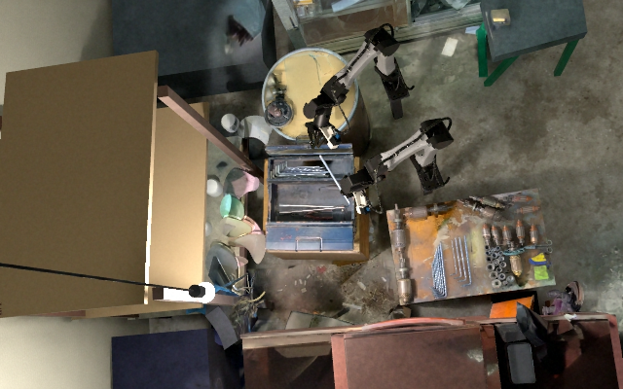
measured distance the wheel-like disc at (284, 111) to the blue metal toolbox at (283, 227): 0.48 m
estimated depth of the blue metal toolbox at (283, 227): 2.87 m
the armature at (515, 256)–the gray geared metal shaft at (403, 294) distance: 0.47 m
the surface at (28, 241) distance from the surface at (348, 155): 1.31 m
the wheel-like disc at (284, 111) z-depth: 2.91 m
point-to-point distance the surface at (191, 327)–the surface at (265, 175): 0.90 m
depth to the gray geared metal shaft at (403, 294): 2.85 m
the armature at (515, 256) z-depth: 2.80 m
